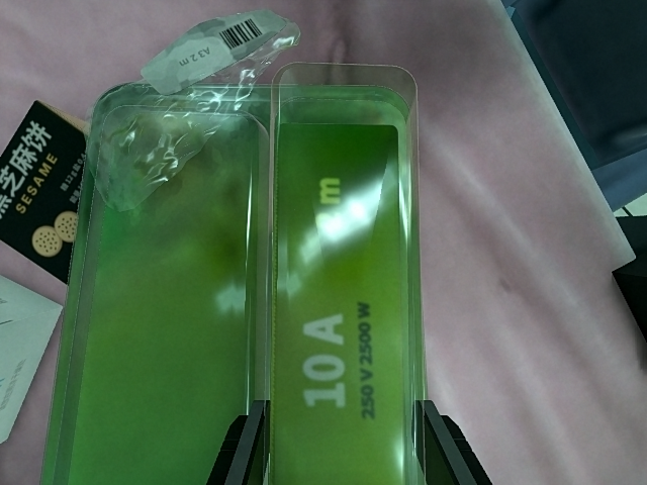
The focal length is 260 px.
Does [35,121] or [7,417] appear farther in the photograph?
[7,417]

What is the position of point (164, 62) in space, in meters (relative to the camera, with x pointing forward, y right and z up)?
(0.127, -0.076, 0.087)

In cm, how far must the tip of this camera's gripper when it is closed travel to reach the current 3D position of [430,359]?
12.8

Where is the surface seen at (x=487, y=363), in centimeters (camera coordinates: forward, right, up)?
(21.7, 13.4, -9.9)

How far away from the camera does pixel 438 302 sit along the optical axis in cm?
21.4

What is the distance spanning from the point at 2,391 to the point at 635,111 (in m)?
0.647

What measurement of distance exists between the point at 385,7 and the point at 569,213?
8.50 inches

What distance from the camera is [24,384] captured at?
21.2 cm

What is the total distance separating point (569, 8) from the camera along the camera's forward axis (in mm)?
299

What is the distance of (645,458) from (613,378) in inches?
3.06

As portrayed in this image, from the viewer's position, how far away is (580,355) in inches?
8.45

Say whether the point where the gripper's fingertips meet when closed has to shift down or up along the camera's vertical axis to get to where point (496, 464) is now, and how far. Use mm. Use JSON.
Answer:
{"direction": "down", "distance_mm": 109}

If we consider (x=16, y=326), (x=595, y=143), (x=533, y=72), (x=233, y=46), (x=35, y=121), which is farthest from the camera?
(x=595, y=143)

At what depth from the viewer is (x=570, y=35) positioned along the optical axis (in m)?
0.311

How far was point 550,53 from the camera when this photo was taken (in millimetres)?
339

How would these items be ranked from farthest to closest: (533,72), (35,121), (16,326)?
(533,72) > (16,326) > (35,121)

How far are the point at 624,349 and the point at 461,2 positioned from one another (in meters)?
0.303

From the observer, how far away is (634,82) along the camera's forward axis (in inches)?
11.18

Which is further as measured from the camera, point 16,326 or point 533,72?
point 533,72

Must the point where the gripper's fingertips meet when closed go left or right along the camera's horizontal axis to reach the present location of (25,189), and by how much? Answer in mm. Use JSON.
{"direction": "left", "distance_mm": 185}

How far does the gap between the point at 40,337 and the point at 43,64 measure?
21.3cm

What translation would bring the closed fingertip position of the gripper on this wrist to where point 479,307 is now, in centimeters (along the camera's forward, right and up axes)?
(10.3, 11.9, 2.3)

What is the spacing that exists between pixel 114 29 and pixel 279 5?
0.128 metres

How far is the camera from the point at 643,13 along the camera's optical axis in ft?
0.826

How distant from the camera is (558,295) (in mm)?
209

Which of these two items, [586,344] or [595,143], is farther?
[595,143]

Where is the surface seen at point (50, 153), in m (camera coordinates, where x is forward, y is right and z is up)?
(0.156, -0.161, 0.053)
